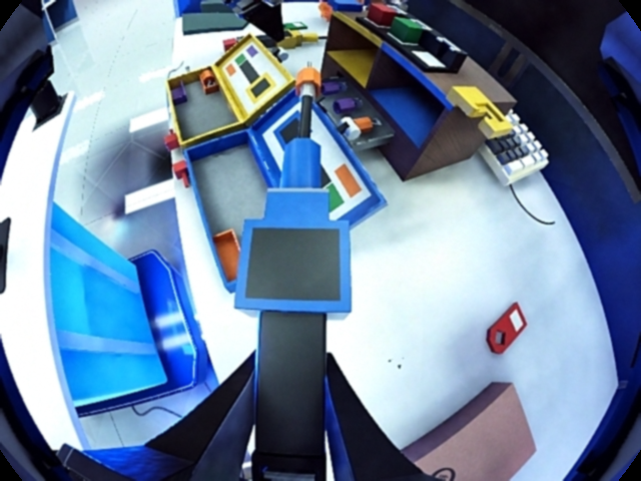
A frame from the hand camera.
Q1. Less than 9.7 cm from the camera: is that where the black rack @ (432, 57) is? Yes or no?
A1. no

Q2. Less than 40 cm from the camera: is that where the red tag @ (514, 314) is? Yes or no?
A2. yes

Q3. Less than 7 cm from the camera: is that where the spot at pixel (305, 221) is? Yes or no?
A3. no

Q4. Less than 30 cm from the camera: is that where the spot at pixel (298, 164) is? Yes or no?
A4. yes

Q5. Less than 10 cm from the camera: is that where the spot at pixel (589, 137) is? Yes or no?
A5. no

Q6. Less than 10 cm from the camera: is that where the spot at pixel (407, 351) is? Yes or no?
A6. no

